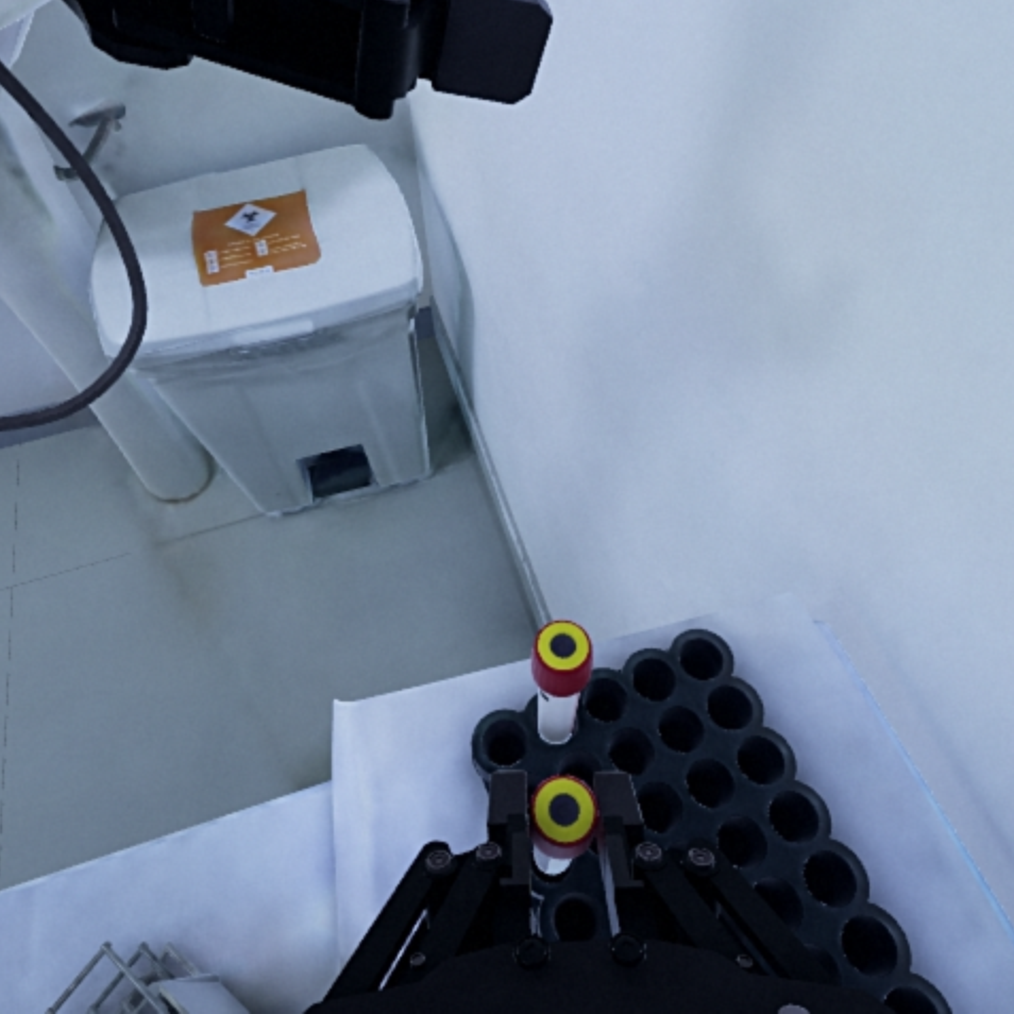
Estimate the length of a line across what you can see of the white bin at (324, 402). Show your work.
Actual size ≈ 49.8 cm
Edge pixels: (242, 168), (315, 496)
Apparent size = √((315 - 242)² + (496 - 168)²) = 336 px
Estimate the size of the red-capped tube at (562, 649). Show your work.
Actual size ≈ 2.1 cm
Edge pixels: (562, 621), (562, 697)
Apparent size = 697 - 621 = 76 px
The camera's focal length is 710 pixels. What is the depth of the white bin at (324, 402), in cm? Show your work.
Distance from the camera = focal length · actual size / apparent size = 710 · 49.8 / 336 = 105.2 cm
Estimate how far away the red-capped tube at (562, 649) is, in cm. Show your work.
Distance from the camera = focal length · actual size / apparent size = 710 · 2.1 / 76 = 19.6 cm
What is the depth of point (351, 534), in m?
1.21
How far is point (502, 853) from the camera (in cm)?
14.1
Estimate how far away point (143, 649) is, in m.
1.12
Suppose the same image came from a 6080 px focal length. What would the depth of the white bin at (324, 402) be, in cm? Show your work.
Distance from the camera = focal length · actual size / apparent size = 6080 · 49.8 / 336 = 901.1 cm
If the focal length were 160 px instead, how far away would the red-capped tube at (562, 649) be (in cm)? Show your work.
Distance from the camera = focal length · actual size / apparent size = 160 · 2.1 / 76 = 4.4 cm
